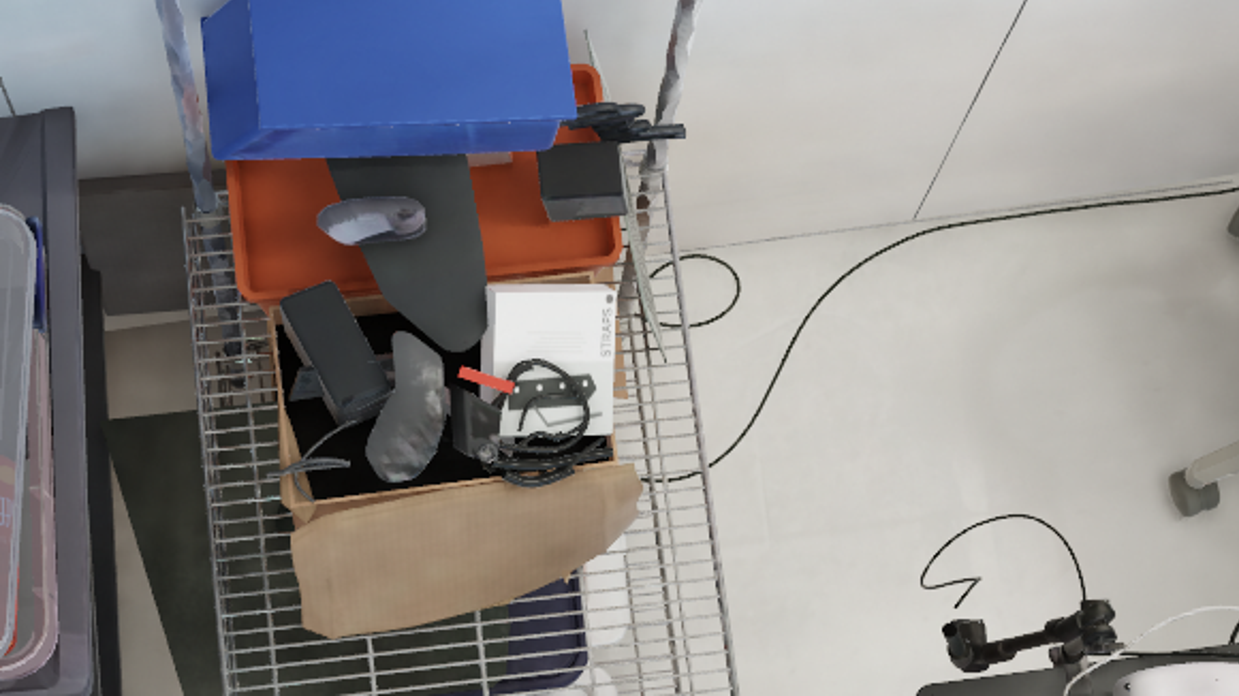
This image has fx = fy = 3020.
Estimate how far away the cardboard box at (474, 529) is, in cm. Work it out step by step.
Actual span ≈ 35.9 cm
Edge pixels: (293, 559), (636, 504)
Apparent span = √((636 - 293)² + (559 - 504)²) = 347 px
Distance from the camera = focal length · actual span / apparent span = 3020 · 35.9 / 347 = 312.4 cm
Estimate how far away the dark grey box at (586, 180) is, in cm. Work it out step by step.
Actual span ≈ 8.7 cm
Edge pixels: (540, 184), (625, 177)
Apparent span = √((625 - 540)² + (184 - 177)²) = 85 px
Distance from the camera = focal length · actual span / apparent span = 3020 · 8.7 / 85 = 309.1 cm
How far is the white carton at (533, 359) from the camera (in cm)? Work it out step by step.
Actual span ≈ 13.3 cm
Edge pixels: (481, 359), (613, 359)
Apparent span = 613 - 481 = 132 px
Distance from the camera = focal length · actual span / apparent span = 3020 · 13.3 / 132 = 304.3 cm
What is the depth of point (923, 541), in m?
4.03
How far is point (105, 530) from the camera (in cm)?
359.4
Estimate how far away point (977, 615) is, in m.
4.00
